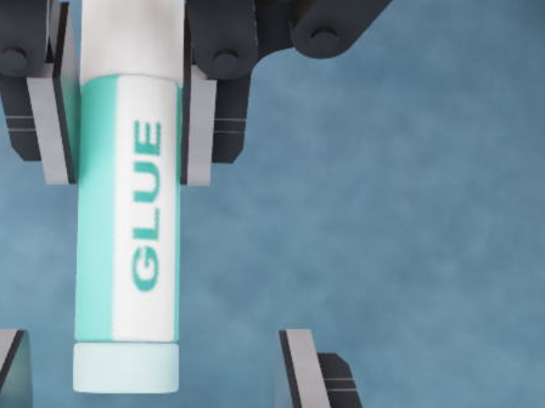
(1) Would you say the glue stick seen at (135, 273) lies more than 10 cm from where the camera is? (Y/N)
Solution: Y
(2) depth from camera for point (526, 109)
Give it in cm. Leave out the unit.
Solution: 40.3
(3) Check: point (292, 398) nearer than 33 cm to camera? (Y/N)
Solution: Y
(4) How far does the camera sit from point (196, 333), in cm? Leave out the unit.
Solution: 38.0
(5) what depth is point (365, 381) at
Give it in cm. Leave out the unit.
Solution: 38.2
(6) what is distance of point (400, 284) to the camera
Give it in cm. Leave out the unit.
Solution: 38.9
